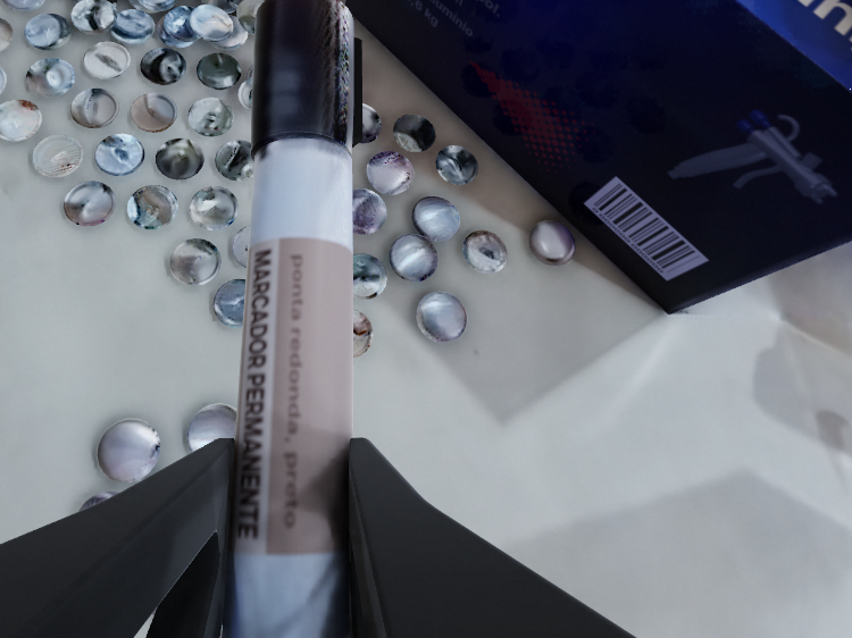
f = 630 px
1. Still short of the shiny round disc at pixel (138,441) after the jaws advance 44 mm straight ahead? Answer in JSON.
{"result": true}
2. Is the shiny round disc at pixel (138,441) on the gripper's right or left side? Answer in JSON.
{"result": "left"}
